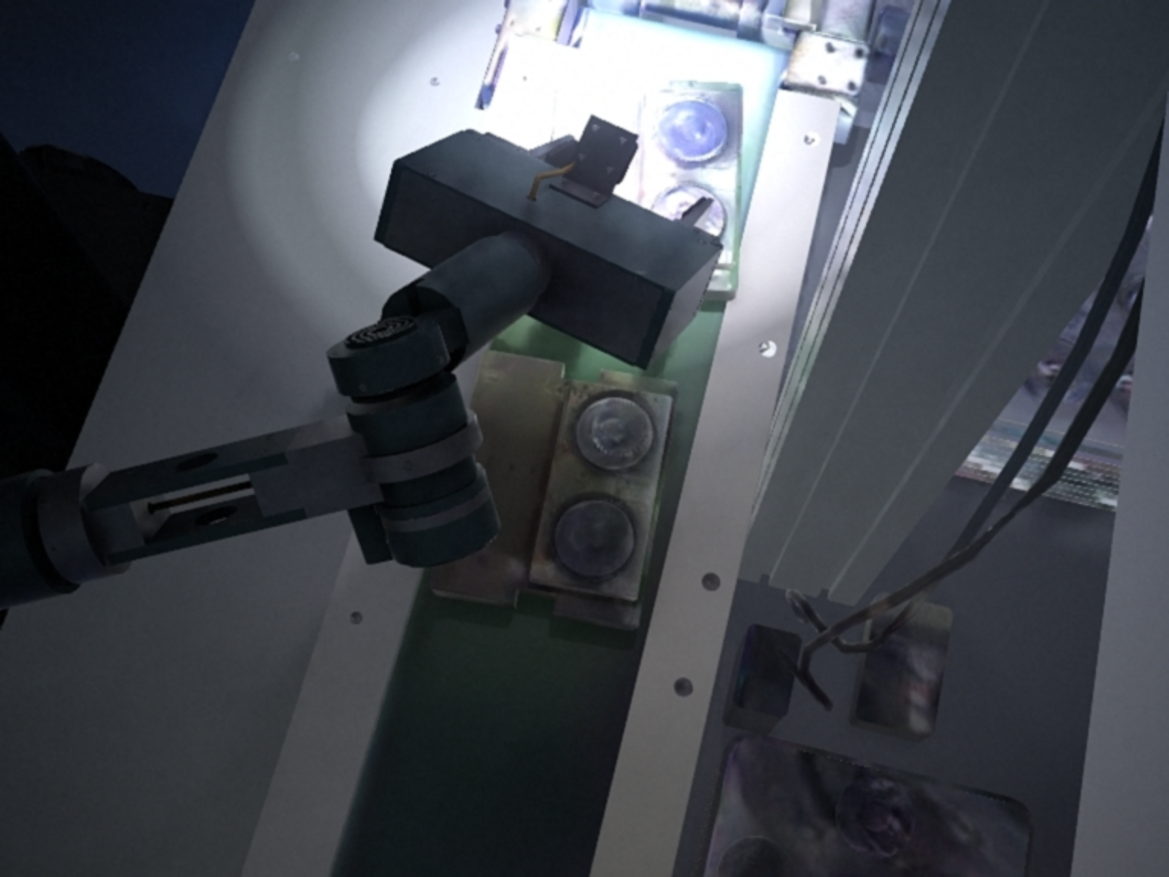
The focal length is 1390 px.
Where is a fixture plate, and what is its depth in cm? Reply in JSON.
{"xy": [524, 466], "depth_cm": 82.2}
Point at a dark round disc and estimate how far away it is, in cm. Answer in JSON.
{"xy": [603, 545], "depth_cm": 79.2}
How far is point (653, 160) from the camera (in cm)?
88.3
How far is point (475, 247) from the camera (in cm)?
61.6
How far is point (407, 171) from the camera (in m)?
0.66
